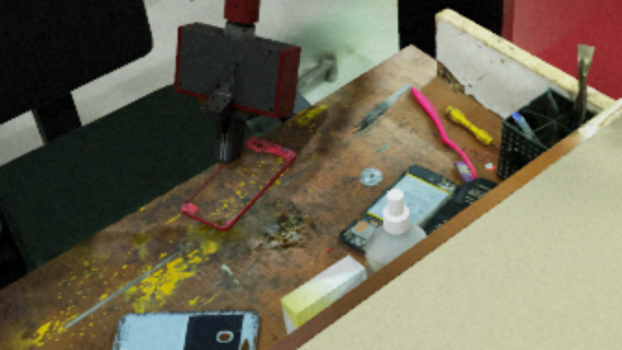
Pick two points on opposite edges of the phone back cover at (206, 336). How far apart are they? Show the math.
Actual span ≈ 15.6 cm
Endpoints: (114, 340), (257, 334)
Apparent span = sqrt((257 - 114)^2 + (340 - 334)^2) = 143 px
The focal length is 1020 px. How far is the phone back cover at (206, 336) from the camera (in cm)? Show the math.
Distance = focal length * actual span / apparent span = 1020 * 15.6 / 143 = 111.3 cm
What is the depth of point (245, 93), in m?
1.236
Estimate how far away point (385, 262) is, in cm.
100.9
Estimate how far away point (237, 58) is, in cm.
122.6
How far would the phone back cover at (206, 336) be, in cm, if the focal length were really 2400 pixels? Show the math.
Distance = focal length * actual span / apparent span = 2400 * 15.6 / 143 = 261.8 cm
